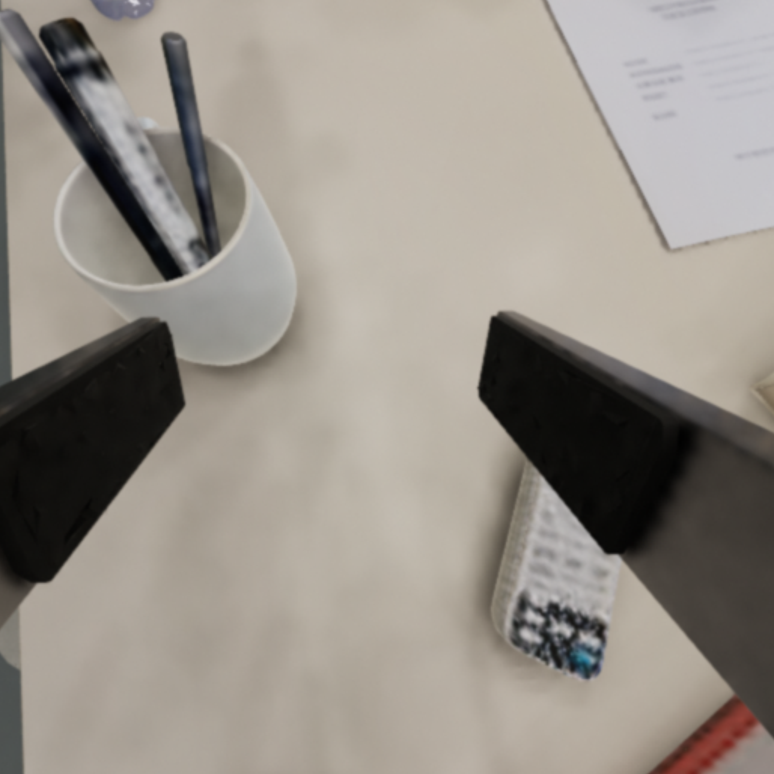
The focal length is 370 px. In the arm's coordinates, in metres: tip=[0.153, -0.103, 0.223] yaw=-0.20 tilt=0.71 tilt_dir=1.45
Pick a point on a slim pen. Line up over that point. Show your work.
Slim pen: pixel (15, 33)
Where the gripper would land: (351, 437)
Gap right in the image ≈ -0.102 m
Gap up in the image ≈ 0.119 m
Image right, in the arm's axes = (cos(yaw), sin(yaw)) = (cos(-0.20), sin(-0.20)) = (0.980, -0.199)
Image up, in the arm's axes = (-sin(yaw), cos(yaw)) = (0.199, 0.980)
Move = gap right · image right + gap up · image up = -0.102 · (0.980, -0.199) + 0.119 · (0.199, 0.980) = (-0.076, 0.137) m
Goal = tip + move = (0.153, -0.103) + (-0.076, 0.137) = (0.077, 0.034) m
Length of the move = √((-0.076)² + 0.137²) = 0.157 m
Lined up already (within 0.02 m)? 0.157 ≥ 0.02, so no
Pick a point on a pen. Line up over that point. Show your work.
Pen: pixel (121, 139)
Where the gripper would land: (351, 437)
Gap right in the image ≈ -0.084 m
Gap up in the image ≈ 0.109 m
Image right, in the arm's axes = (cos(yaw), sin(yaw)) = (cos(-0.20), sin(-0.20)) = (0.980, -0.199)
Image up, in the arm's axes = (-sin(yaw), cos(yaw)) = (0.199, 0.980)
Move = gap right · image right + gap up · image up = -0.084 · (0.980, -0.199) + 0.109 · (0.199, 0.980) = (-0.061, 0.124) m
Goal = tip + move = (0.153, -0.103) + (-0.061, 0.124) = (0.092, 0.021) m
Length of the move = √((-0.061)² + 0.124²) = 0.138 m
Lined up already (within 0.02 m)? 0.138 ≥ 0.02, so no
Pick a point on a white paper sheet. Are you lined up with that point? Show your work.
White paper sheet: pixel (706, 143)
Where the gripper would land: (351, 437)
Gap right in the image ≈ 0.274 m
Gap up in the image ≈ 0.207 m
Image right, in the arm's axes = (cos(yaw), sin(yaw)) = (cos(-0.20), sin(-0.20)) = (0.980, -0.199)
Image up, in the arm's axes = (-sin(yaw), cos(yaw)) = (0.199, 0.980)
Move = gap right · image right + gap up · image up = 0.274 · (0.980, -0.199) + 0.207 · (0.199, 0.980) = (0.310, 0.148) m
Goal = tip + move = (0.153, -0.103) + (0.310, 0.148) = (0.463, 0.045) m
Length of the move = √(0.310² + 0.148²) = 0.344 m
Lined up (within 0.02 m)? 0.344 ≥ 0.02, so no
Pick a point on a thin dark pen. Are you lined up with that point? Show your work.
Thin dark pen: pixel (173, 54)
Where the gripper would land: (351, 437)
Gap right in the image ≈ -0.053 m
Gap up in the image ≈ 0.120 m
Image right, in the arm's axes = (cos(yaw), sin(yaw)) = (cos(-0.20), sin(-0.20)) = (0.980, -0.199)
Image up, in the arm's axes = (-sin(yaw), cos(yaw)) = (0.199, 0.980)
Move = gap right · image right + gap up · image up = -0.053 · (0.980, -0.199) + 0.120 · (0.199, 0.980) = (-0.028, 0.128) m
Goal = tip + move = (0.153, -0.103) + (-0.028, 0.128) = (0.125, 0.025) m
Length of the move = √((-0.028)² + 0.128²) = 0.131 m
Lined up (within 0.02 m)? 0.131 ≥ 0.02, so no
